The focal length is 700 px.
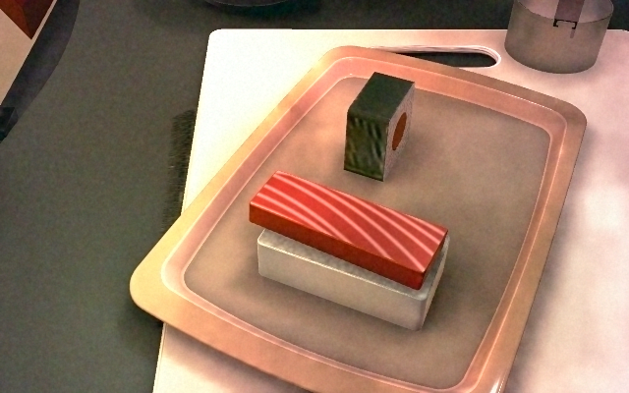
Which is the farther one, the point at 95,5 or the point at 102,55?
the point at 95,5

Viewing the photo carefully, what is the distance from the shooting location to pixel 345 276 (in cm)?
26.8

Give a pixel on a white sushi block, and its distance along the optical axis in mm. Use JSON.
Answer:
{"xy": [296, 264], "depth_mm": 276}

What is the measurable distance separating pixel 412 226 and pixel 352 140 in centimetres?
7.1

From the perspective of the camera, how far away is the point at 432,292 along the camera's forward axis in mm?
275

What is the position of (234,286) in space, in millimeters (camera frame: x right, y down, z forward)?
(-33, 37, 287)

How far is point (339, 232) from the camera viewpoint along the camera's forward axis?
0.266 metres

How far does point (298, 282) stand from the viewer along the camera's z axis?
0.283 metres

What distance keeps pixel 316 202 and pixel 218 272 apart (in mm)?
52

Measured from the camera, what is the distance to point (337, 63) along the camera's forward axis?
40.0 centimetres

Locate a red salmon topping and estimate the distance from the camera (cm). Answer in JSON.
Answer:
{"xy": [287, 214], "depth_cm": 27.3}

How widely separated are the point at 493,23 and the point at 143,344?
0.324 m

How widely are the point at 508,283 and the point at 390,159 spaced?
8.3 cm

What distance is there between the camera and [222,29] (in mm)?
449

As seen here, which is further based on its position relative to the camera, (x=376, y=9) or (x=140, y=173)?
(x=376, y=9)

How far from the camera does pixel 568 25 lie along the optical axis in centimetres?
39.5

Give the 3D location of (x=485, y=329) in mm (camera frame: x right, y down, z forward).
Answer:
(67, 52, 273)

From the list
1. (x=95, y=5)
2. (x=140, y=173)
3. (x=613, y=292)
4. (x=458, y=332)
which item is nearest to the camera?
(x=458, y=332)

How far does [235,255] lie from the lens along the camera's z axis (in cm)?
29.9
